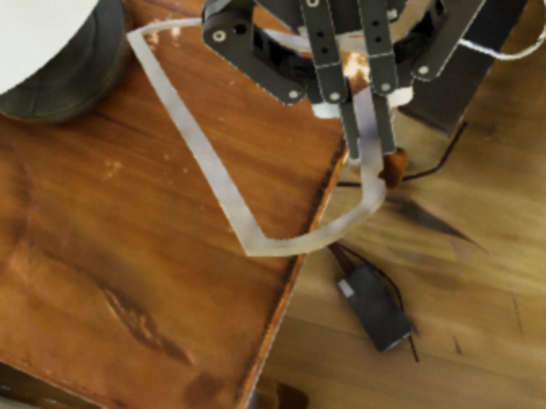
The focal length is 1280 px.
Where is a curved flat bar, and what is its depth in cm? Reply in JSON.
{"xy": [228, 197], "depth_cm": 56.8}
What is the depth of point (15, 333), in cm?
106.9
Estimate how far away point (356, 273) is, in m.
1.522
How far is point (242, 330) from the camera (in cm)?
104.4
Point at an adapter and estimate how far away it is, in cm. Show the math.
Pixel: (359, 289)
Endpoints: (351, 271), (396, 342)
Span in the image = √((396 − 351)² + (342 − 271)²) = 84 px
Physical span ≈ 9.9 cm
Depth = focal length × physical span ÷ span in the image = 1280 × 9.9 ÷ 84 = 150.9 cm
